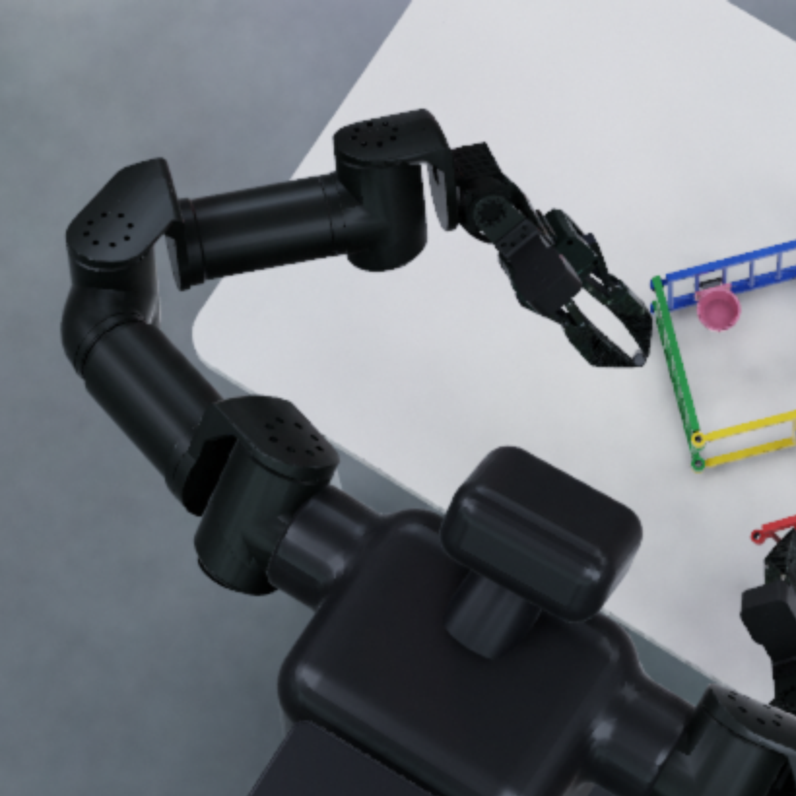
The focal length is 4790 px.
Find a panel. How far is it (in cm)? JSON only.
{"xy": [663, 332], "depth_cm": 473.7}
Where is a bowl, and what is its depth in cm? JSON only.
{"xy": [723, 301], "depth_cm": 474.3}
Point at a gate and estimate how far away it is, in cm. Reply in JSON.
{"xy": [783, 443], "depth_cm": 472.5}
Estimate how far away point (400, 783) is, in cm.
386.6
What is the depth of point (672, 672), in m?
5.490
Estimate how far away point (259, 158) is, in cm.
566.3
